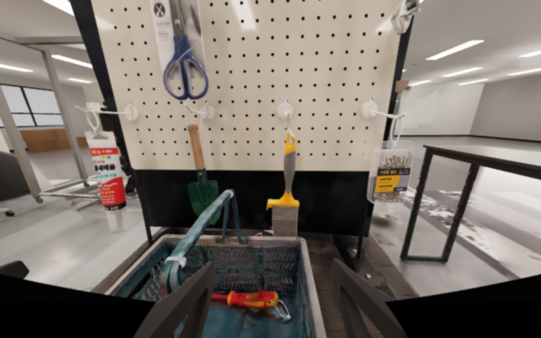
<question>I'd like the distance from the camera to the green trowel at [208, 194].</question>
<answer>~362 mm</answer>
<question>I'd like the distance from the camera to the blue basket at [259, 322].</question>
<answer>~337 mm</answer>
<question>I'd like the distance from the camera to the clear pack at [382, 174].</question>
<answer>~306 mm</answer>
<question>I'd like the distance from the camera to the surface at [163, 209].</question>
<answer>~607 mm</answer>
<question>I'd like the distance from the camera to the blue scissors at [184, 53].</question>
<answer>~274 mm</answer>
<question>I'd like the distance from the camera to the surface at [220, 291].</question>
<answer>~386 mm</answer>
